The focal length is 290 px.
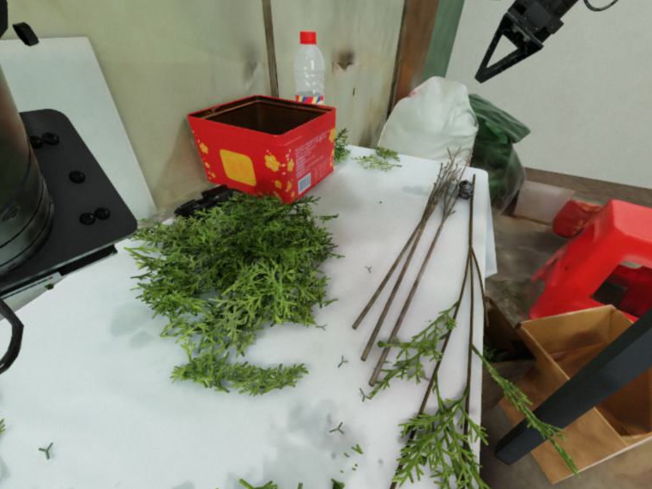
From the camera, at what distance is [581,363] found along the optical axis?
102.7 cm

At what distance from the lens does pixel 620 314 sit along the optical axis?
892mm

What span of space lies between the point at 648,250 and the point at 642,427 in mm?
553

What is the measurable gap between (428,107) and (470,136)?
0.703ft

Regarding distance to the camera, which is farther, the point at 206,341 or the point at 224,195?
the point at 224,195

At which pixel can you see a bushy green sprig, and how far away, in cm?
[171,298], 27.0 cm

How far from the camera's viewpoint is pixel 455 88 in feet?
3.672

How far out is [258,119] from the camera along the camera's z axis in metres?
0.617

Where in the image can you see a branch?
[416,460]

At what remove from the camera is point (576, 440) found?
2.372ft

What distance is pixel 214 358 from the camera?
0.846 ft

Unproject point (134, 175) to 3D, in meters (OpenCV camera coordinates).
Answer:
(-0.275, -0.099, 0.411)

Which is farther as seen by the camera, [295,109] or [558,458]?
[558,458]

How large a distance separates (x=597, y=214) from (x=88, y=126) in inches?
65.19

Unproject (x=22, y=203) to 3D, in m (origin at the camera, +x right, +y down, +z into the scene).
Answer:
(-0.087, -0.012, 0.082)

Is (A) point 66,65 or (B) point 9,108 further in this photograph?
(A) point 66,65

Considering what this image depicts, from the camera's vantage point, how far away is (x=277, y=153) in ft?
1.361

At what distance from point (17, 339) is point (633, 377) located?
0.794 meters

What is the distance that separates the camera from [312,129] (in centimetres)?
46.6
